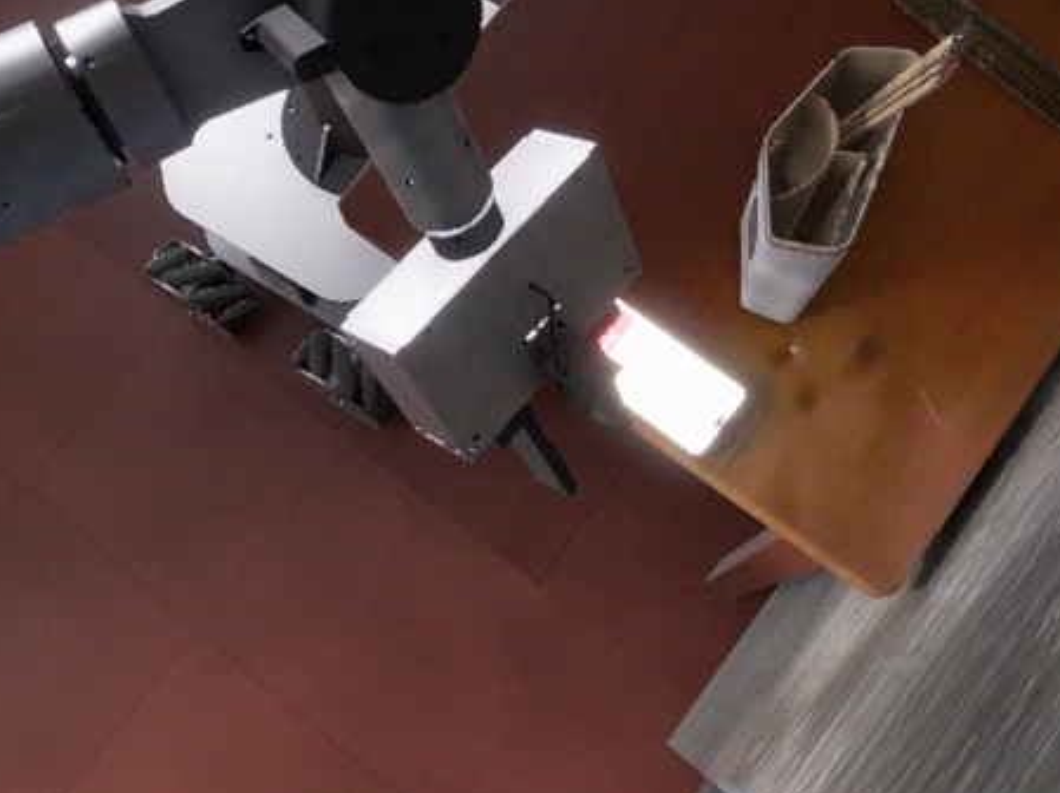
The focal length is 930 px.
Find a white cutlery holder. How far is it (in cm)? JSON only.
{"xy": [813, 237], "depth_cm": 80.6}
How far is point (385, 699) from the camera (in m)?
1.50
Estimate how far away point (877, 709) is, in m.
0.67
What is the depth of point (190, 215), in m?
1.35
